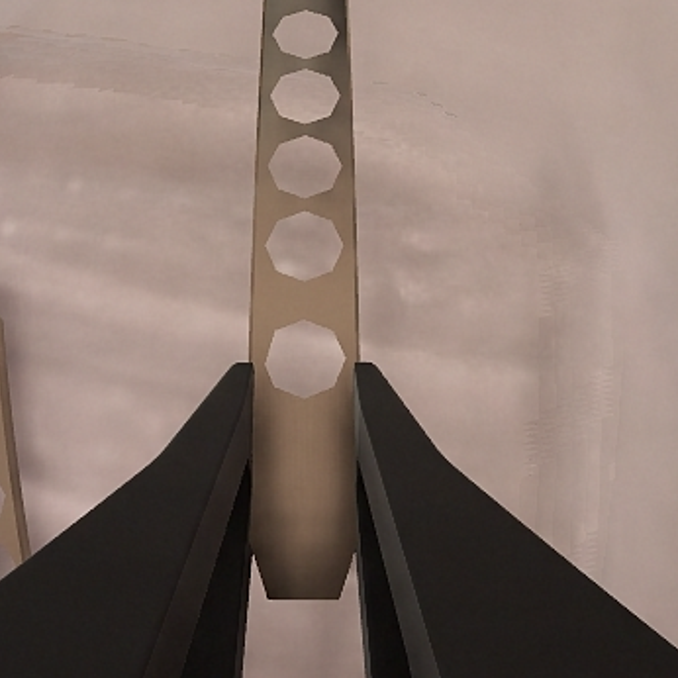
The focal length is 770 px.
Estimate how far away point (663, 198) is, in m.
0.195
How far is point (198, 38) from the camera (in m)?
0.217
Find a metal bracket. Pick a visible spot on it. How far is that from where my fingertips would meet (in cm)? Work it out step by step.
Where the fingertips would meet: at (304, 392), depth ≈ 11.8 cm
Metal bracket: at (296, 459), depth ≈ 11.0 cm
Forward = object depth - fingertip depth = 11.0 - 11.8 = -0.8 cm
Right of the fingertips ≈ -0.1 cm
Down from the fingertips ≈ 0.8 cm
Straight-line distance = √(forward² + right² + down²) = √((-0.8)² + (-0.1)² + 0.8²) = 1.1 cm
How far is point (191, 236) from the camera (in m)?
0.182
